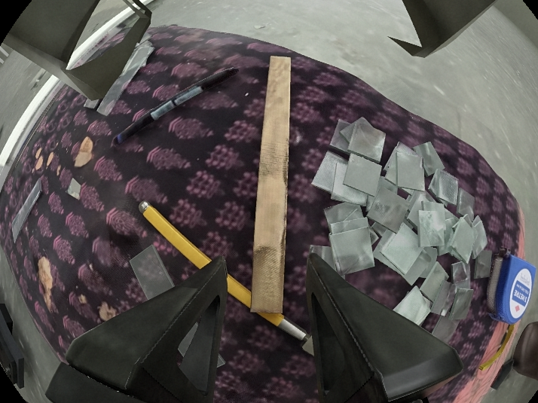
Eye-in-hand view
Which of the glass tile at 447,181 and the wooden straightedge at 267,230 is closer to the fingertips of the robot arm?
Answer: wooden straightedge
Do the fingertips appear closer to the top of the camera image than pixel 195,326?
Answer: yes
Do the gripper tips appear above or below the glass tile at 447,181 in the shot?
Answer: below
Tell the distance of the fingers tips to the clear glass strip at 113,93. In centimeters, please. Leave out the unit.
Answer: 26.4
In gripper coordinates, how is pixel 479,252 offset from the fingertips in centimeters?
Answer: 19.3 to the right, 3.3 down, 2.9 forward
